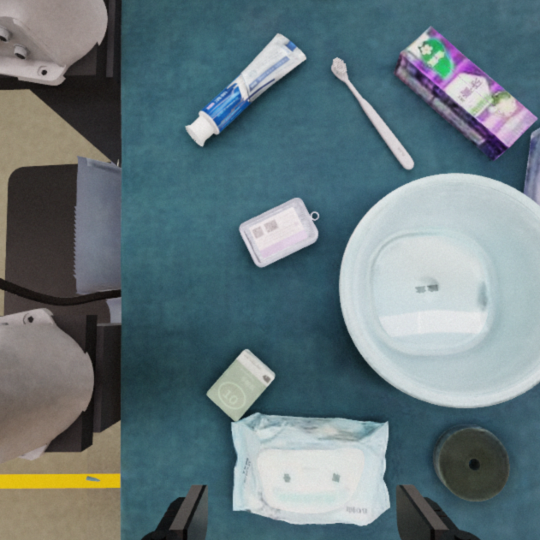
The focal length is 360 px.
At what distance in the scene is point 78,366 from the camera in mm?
443

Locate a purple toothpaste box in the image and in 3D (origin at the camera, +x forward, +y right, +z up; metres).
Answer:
(447, 68), at (0.468, 0.230, 0.260)

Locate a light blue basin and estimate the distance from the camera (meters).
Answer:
[459,325], 0.460 meters

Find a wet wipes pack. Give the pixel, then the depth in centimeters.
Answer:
[336,457], 40.0 centimeters

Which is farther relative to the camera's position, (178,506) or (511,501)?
(511,501)

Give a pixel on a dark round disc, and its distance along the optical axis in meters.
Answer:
[451,463], 0.426 meters

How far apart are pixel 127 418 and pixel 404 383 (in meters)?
0.354

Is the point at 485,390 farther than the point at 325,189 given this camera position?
No

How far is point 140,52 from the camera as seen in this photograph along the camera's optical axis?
0.538m

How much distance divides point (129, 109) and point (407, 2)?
0.430 m

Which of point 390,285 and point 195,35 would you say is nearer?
point 390,285

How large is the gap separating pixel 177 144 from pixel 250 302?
9.74 inches

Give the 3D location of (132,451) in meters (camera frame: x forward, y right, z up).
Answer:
(0.466, -0.180, -0.238)

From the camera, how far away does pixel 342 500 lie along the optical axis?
394mm

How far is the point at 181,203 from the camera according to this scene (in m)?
0.506

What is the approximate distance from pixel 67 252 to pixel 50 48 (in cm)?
72.4

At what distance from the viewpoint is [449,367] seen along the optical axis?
1.440ft

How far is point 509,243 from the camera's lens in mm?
442

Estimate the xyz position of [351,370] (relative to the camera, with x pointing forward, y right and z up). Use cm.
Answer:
(46.4, 10.7, -13.3)

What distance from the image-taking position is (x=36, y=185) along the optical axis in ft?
3.669

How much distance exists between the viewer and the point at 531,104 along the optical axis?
0.498 metres
